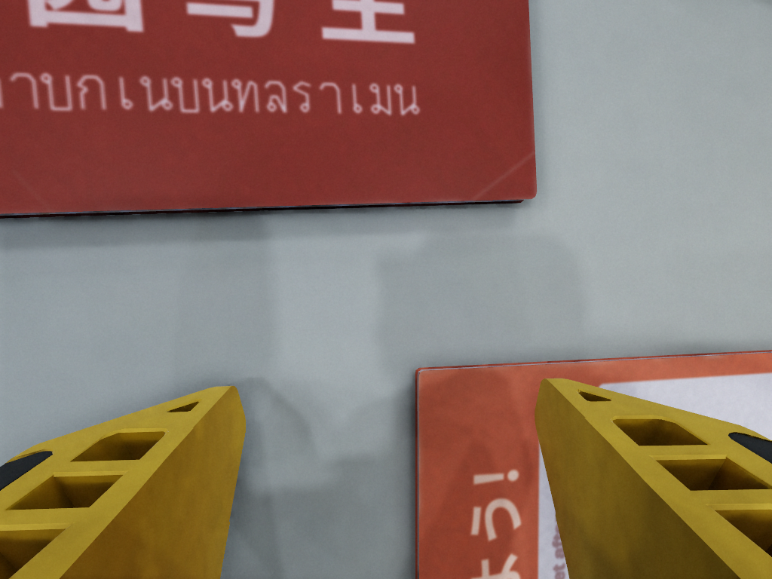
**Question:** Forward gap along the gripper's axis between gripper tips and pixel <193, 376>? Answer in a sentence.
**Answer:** Ignoring sideways offset, pixel <193, 376> is ahead of the fingertips along the tool axis by 0.7 cm.

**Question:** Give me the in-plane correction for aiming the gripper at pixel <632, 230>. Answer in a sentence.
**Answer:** To point right at pixel <632, 230>, I need to shift 7.6 cm right and 2.1 cm up.

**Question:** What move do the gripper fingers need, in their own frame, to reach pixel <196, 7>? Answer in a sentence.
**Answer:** The end effector reaches pixel <196, 7> with its fingertips after moving 4.4 cm left, 7.8 cm up and 4.5 cm forward.

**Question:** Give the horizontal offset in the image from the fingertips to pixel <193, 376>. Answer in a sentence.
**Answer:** The left/right displacement of pixel <193, 376> relative to the tool tip is 4.9 cm left.

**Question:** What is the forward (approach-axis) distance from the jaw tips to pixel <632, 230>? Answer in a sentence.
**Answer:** The forward distance from the fingertips along the approach axis to pixel <632, 230> is 4.8 cm.

